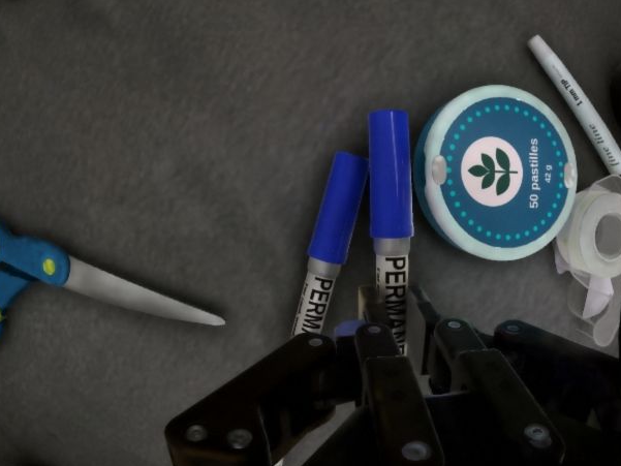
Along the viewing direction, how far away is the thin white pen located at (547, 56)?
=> Close to 7 inches.
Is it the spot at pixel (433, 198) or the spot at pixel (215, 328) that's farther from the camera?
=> The spot at pixel (215, 328) is the farther one.
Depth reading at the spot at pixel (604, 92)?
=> Estimated at 7 inches.
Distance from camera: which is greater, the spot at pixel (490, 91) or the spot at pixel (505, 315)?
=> The spot at pixel (505, 315) is more distant.
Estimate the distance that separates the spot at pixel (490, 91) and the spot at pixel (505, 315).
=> Best guess: 4 inches.
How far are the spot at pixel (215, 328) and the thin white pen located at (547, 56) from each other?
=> ~8 inches
